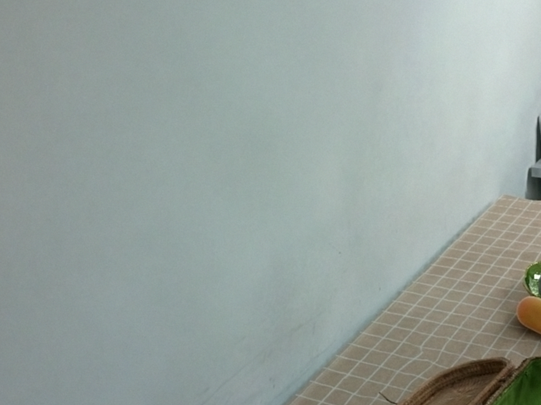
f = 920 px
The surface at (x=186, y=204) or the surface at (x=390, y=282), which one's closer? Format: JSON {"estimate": "surface at (x=186, y=204)"}
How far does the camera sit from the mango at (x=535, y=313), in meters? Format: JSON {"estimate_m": 1.71}
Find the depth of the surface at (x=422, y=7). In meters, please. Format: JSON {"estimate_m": 1.88}
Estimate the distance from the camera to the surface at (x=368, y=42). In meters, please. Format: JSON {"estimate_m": 1.70}
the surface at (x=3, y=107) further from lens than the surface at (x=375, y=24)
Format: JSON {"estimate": false}
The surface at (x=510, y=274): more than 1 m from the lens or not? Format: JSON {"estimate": true}
